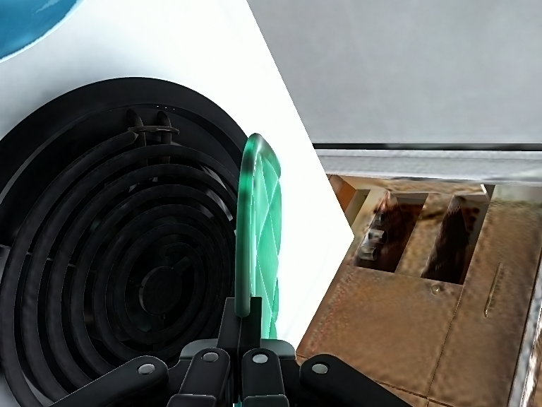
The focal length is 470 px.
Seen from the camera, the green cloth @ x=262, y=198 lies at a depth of 25 centimetres.
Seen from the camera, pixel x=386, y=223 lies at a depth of 208 centimetres.
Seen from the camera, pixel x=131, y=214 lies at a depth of 31 centimetres.
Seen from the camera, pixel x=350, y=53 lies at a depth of 59 centimetres.
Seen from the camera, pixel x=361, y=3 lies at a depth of 53 centimetres.
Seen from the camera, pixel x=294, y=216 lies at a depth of 41 centimetres.
